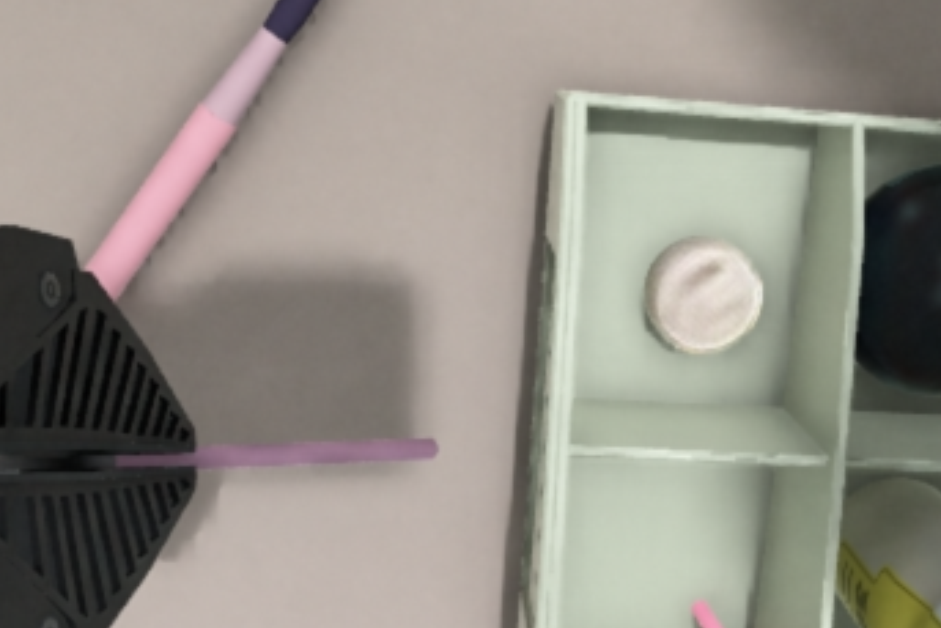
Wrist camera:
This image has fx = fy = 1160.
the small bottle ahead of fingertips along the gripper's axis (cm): 10.6
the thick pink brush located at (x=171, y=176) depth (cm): 29.7
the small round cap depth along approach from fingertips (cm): 12.1
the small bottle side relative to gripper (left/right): right
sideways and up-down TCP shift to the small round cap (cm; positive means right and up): [+11.2, +4.5]
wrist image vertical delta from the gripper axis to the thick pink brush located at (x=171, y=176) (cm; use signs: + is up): +7.2
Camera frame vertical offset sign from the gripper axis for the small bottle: down
